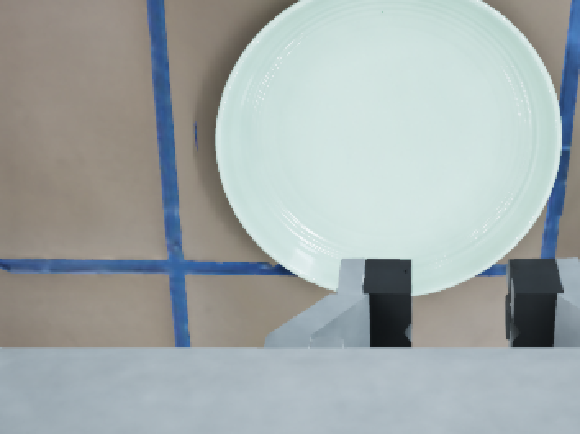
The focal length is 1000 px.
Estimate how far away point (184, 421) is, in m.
0.141
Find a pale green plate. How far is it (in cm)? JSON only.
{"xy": [389, 97], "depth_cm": 57.9}
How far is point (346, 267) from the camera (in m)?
0.200
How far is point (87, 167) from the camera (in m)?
0.596
